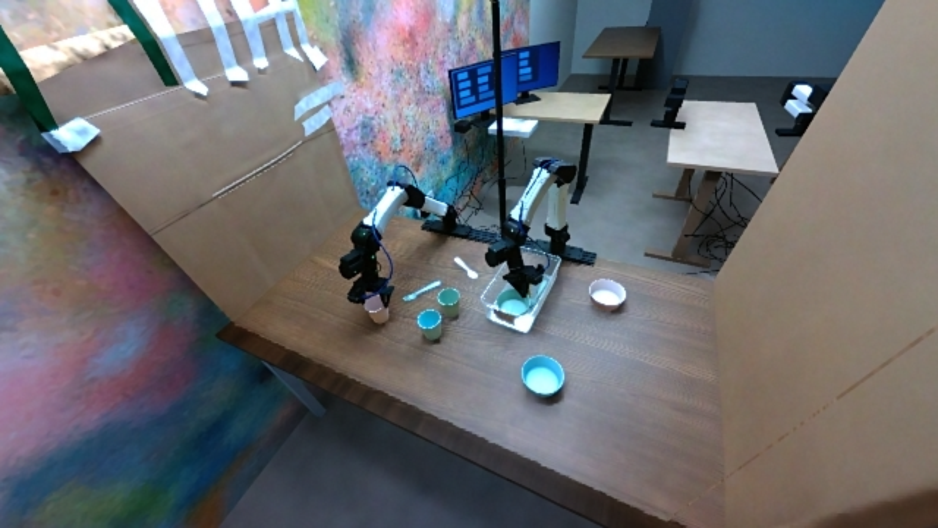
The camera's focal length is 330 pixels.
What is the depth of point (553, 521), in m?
1.36
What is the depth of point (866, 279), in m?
0.52
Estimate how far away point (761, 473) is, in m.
0.65
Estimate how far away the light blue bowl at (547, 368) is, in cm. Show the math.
Actual size ≈ 12.2 cm
Edge pixels: (533, 356), (552, 394)
Size in pixels = √((552 − 533)² + (394 − 356)²) = 42 px
Distance = focal length × actual size / size in pixels = 330 × 12.2 / 42 = 95.9 cm
